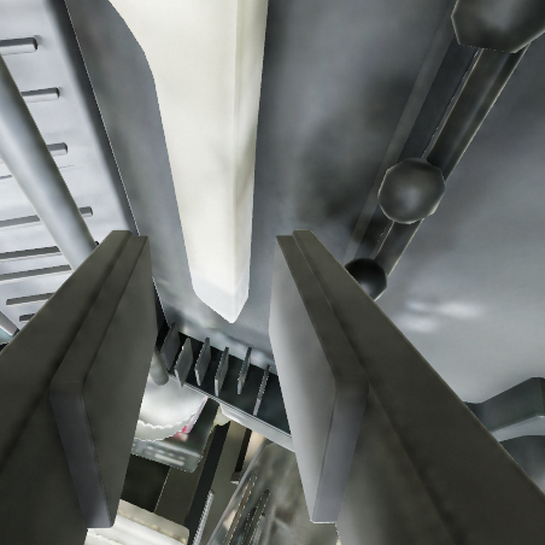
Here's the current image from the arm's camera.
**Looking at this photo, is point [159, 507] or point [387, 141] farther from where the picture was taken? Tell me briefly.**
The farther one is point [159, 507].

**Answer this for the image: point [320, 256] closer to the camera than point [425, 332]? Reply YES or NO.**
YES

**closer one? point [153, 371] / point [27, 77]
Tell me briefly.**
Point [27, 77], it seems.

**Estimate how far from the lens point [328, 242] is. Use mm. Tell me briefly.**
The depth is 99 mm.

